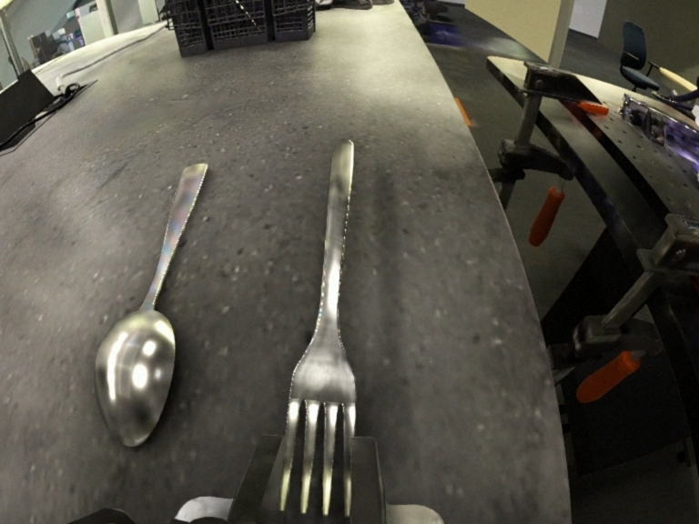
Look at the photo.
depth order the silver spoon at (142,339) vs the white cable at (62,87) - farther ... the white cable
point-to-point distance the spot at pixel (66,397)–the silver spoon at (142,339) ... 5.6cm
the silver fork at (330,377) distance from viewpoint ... 10.6cm
